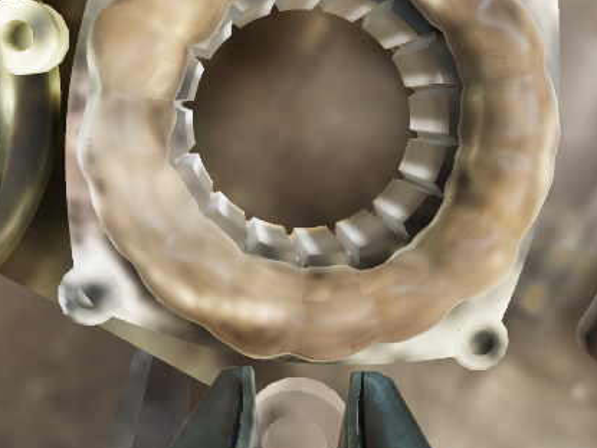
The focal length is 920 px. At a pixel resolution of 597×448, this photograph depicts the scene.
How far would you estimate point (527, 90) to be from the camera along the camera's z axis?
0.137m

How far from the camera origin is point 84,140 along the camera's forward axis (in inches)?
5.31

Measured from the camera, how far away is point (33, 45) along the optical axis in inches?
5.11

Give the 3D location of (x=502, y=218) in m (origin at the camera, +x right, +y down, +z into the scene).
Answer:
(0.031, -0.001, 0.139)

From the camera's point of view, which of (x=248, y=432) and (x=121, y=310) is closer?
(x=248, y=432)

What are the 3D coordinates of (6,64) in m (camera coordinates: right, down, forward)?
(-0.041, -0.022, 0.130)

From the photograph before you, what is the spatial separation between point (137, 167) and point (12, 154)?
1.8 cm

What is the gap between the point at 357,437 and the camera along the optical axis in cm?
8.3

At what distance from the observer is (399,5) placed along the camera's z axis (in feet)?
0.477

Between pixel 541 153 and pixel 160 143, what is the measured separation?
5.8 centimetres

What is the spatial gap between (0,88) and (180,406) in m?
0.634

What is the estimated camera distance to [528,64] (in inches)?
5.35

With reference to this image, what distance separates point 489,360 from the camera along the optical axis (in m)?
0.154

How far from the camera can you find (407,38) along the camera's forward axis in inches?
6.06

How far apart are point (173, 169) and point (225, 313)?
2.4 centimetres

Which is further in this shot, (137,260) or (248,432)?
(137,260)
